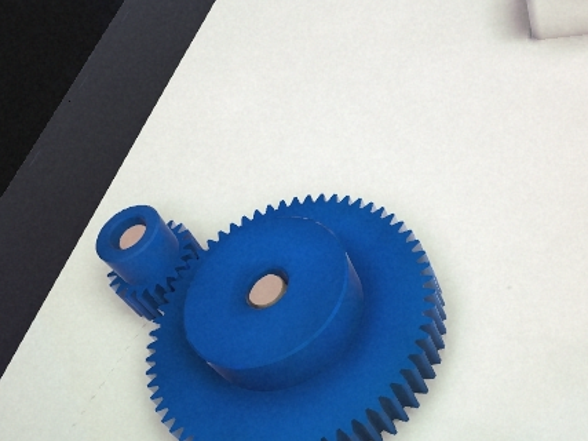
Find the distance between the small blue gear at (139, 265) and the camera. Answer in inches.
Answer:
6.3 inches
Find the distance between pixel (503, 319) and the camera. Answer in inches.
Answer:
5.4 inches
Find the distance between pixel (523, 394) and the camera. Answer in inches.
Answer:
5.0 inches
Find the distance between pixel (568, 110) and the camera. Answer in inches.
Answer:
6.4 inches
